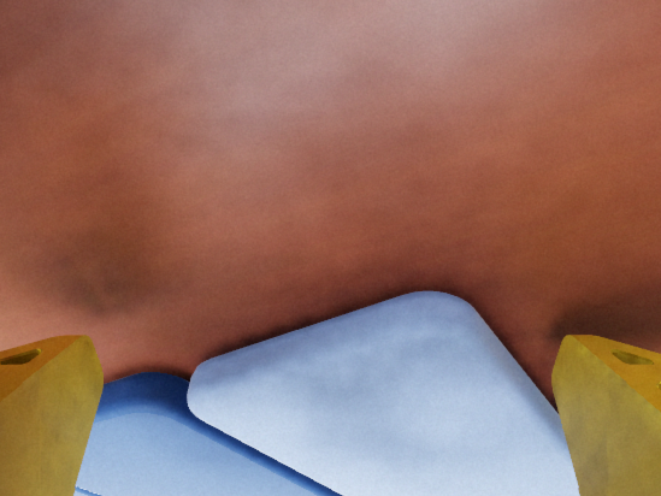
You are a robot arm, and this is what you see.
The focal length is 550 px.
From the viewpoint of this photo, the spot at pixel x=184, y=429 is 0.139 m away.
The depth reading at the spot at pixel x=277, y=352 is 0.117 m.
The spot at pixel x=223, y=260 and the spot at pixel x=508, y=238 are 0.052 m apart.
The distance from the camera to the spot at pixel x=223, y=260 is 0.104 m.
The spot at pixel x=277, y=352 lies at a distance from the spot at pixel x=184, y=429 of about 0.041 m.
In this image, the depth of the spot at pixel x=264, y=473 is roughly 0.161 m.
